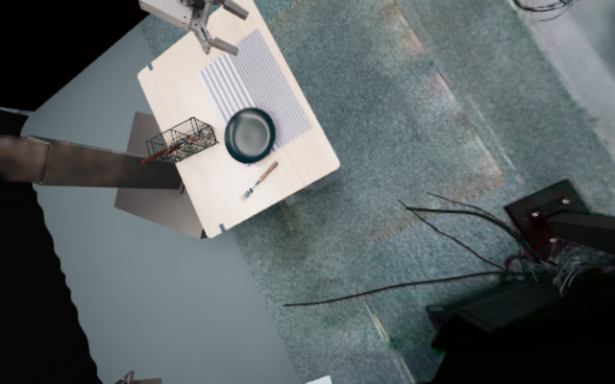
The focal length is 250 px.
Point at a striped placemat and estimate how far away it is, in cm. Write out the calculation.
Pixel: (254, 72)
Edge pixels: (219, 115), (285, 79)
Size in pixels = √((285 − 219)² + (115 − 79)²) = 75 px
True size ≈ 29.7 cm
Distance = focal length × true size ÷ size in pixels = 250 × 29.7 ÷ 75 = 99.0 cm
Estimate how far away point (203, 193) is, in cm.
102.2
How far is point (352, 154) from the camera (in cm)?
153.4
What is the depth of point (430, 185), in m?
1.42
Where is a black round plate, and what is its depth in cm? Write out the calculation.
Pixel: (253, 139)
Edge pixels: (249, 107), (249, 164)
Size in pixels = 164 − 107 = 57 px
True size ≈ 21.1 cm
Distance = focal length × true size ÷ size in pixels = 250 × 21.1 ÷ 57 = 92.5 cm
